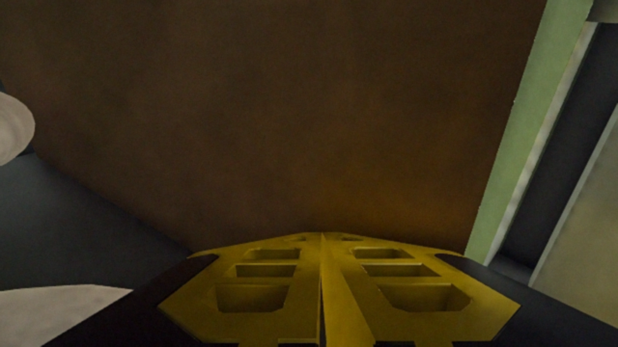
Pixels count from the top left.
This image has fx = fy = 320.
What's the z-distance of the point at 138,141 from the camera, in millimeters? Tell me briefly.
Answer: Roughly 132 millimeters.
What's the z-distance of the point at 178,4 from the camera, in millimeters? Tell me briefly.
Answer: Roughly 86 millimeters.
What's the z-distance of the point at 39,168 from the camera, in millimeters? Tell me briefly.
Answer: Roughly 214 millimeters.
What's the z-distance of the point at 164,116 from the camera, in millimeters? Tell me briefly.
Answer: Roughly 113 millimeters.
